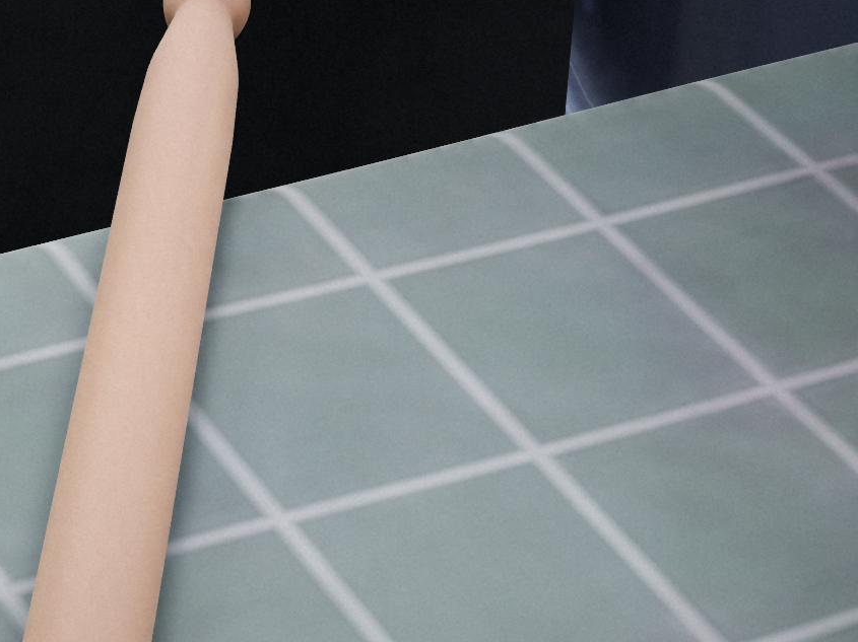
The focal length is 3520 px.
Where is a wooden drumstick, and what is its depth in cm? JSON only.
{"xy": [83, 571], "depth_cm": 42.1}
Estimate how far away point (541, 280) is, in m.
0.515
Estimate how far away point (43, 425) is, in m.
0.477
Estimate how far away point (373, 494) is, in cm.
46.8
